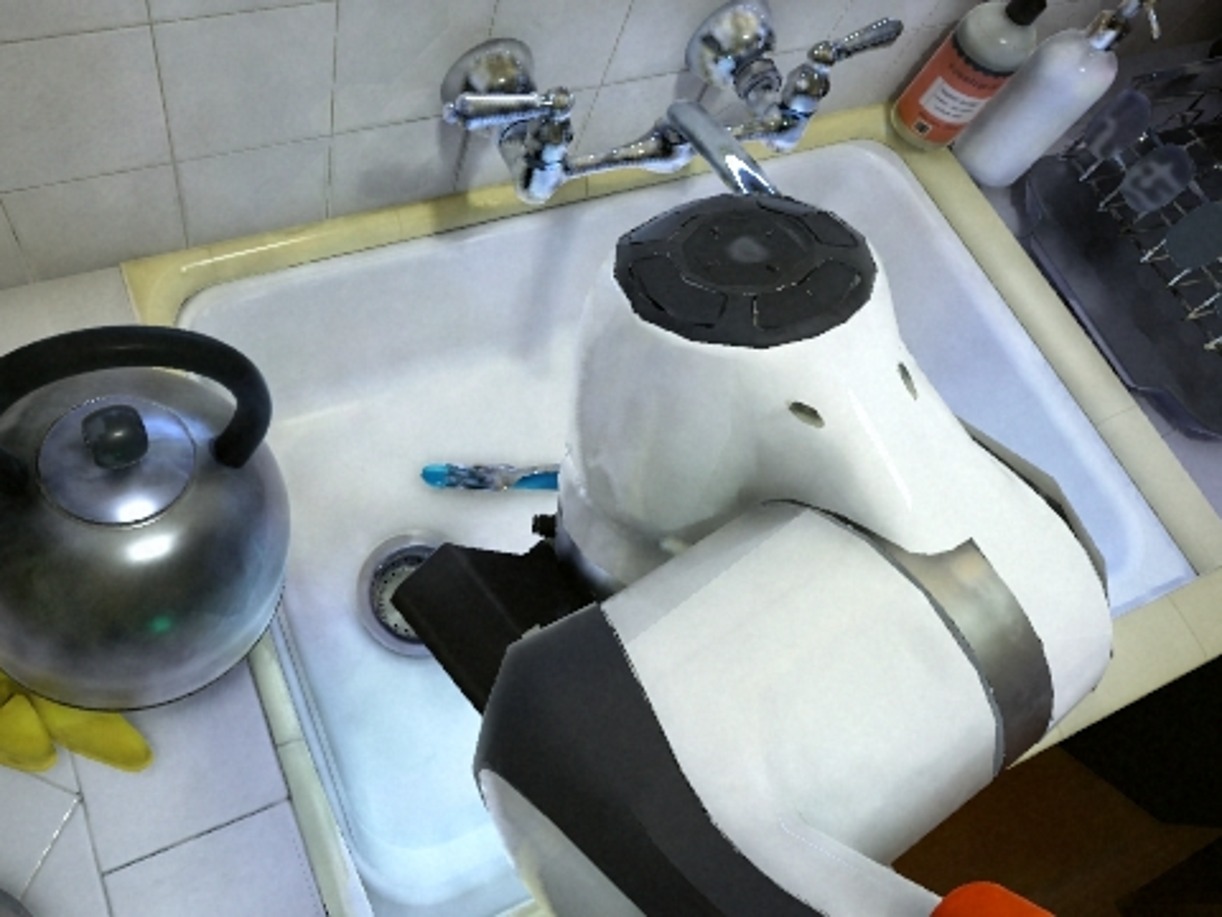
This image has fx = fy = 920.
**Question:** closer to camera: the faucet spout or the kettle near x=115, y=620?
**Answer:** The kettle

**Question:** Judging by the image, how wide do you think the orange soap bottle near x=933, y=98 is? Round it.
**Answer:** 6 cm

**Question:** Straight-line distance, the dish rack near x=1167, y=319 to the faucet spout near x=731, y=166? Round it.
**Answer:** 55 cm

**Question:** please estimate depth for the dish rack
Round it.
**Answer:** 84 cm

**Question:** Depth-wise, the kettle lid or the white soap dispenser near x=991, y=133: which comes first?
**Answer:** The kettle lid

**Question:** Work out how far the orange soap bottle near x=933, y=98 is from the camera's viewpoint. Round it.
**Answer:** 84 cm

